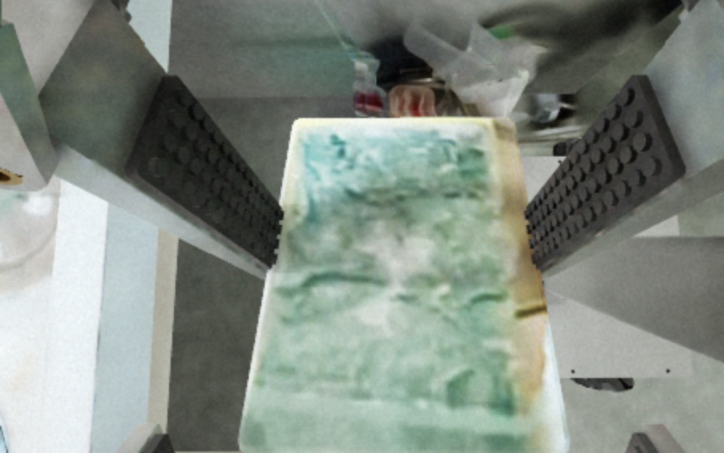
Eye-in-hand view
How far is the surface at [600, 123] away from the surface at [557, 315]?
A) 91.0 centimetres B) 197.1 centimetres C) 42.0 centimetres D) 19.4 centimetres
A

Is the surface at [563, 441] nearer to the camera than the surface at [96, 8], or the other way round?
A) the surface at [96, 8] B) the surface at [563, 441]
A

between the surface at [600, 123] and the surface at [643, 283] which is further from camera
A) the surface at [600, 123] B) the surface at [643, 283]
B

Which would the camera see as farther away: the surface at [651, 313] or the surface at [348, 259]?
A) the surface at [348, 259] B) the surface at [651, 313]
B

